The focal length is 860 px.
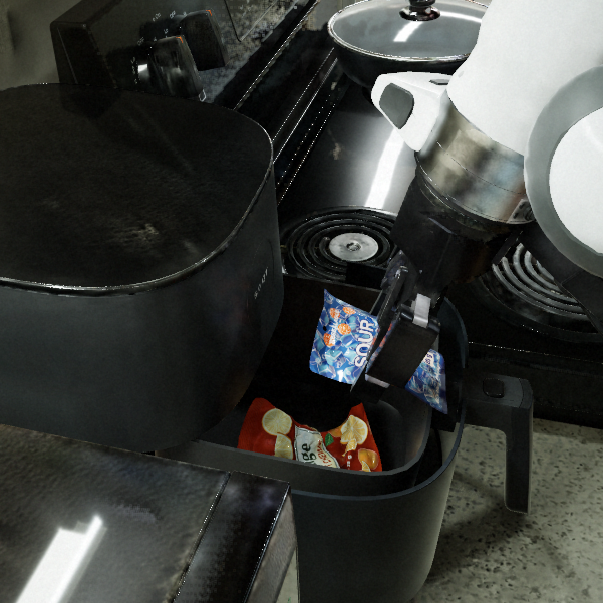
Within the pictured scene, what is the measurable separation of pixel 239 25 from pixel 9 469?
671mm

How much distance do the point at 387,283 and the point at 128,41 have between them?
0.32 m

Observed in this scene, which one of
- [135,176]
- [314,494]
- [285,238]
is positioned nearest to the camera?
[314,494]

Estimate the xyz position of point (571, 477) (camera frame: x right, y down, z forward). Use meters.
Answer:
(0.235, 0.153, 0.752)

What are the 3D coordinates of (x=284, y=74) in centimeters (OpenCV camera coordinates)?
(-2.3, -30.8, 117.3)

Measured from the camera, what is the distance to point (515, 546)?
0.70m

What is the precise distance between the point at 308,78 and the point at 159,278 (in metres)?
0.81

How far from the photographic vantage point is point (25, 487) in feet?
1.31

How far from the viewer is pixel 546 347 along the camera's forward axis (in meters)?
0.81

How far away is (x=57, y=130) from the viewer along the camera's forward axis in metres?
0.64

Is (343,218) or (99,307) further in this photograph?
(343,218)

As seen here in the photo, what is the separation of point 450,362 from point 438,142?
0.932 ft

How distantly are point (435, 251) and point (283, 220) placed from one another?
47.8cm

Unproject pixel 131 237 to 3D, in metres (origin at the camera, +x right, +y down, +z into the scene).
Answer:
(-0.106, -0.040, 0.540)

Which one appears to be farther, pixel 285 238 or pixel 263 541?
pixel 285 238

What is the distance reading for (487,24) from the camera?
1.539ft

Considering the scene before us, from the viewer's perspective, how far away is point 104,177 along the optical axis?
59.4cm

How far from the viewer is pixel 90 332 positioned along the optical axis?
51.7 centimetres

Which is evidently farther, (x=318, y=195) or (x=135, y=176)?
(x=318, y=195)

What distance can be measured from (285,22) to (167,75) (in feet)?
1.25

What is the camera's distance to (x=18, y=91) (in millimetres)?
690

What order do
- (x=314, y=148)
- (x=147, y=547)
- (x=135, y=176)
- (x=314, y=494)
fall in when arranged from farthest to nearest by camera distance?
1. (x=314, y=148)
2. (x=135, y=176)
3. (x=314, y=494)
4. (x=147, y=547)

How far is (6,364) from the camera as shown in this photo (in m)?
0.55
